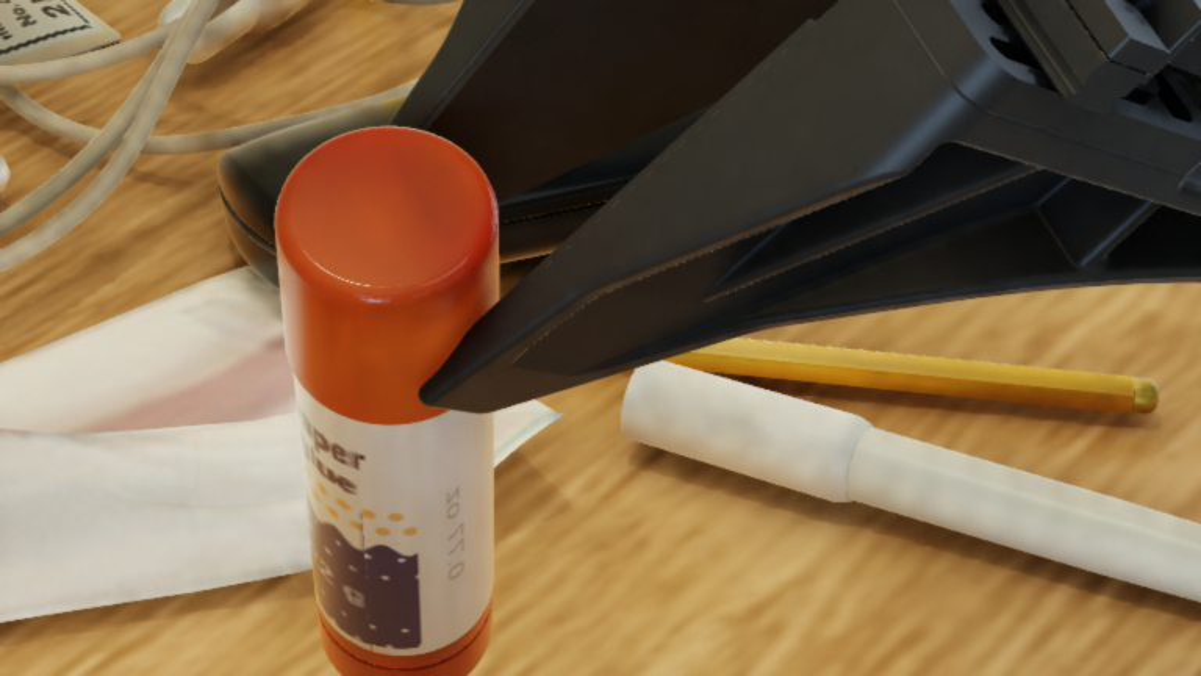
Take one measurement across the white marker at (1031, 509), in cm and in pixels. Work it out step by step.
Actual size ≈ 1.4 cm
Edge pixels: (1019, 550), (1041, 477)
Apparent size = √((1041 - 1019)² + (550 - 477)²) = 76 px
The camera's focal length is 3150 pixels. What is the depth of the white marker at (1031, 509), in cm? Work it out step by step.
Depth = focal length × actual size / apparent size = 3150 × 1.4 / 76 = 58.0 cm
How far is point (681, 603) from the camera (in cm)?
55.3
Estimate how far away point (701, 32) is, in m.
0.40
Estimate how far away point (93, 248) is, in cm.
65.3
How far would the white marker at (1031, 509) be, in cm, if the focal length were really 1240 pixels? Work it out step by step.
Depth = focal length × actual size / apparent size = 1240 × 1.4 / 76 = 22.8 cm
